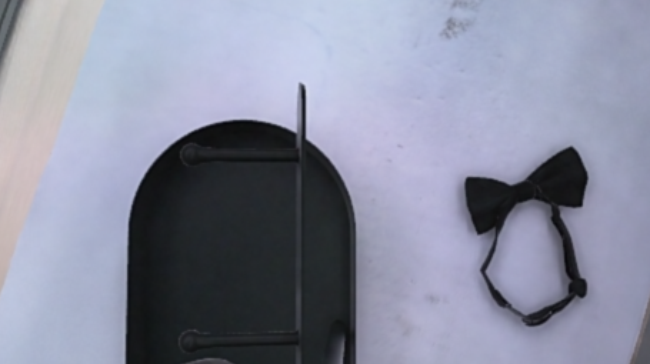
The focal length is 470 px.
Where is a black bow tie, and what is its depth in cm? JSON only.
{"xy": [555, 182], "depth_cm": 37.2}
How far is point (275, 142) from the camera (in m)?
0.354
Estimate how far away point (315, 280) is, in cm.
34.9
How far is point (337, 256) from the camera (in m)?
0.350
